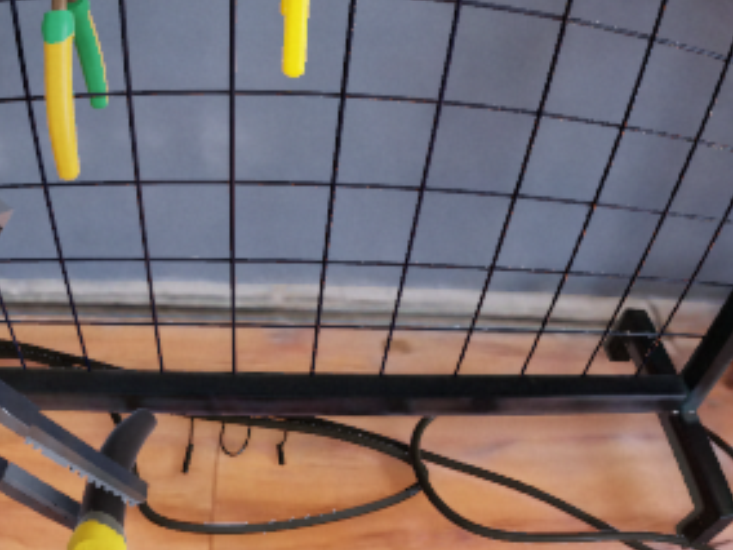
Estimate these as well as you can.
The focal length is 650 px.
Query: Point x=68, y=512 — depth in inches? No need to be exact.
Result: 9 in
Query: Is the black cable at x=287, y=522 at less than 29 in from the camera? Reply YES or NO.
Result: YES
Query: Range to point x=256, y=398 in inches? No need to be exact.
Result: 22 in
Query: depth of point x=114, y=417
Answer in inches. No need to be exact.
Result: 24 in
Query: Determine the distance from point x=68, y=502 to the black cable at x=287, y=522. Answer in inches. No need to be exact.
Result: 14 in
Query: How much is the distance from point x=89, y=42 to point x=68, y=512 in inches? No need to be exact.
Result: 12 in
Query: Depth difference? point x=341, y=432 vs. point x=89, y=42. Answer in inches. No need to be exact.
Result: 10 in
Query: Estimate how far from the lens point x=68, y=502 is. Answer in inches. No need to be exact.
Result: 9 in
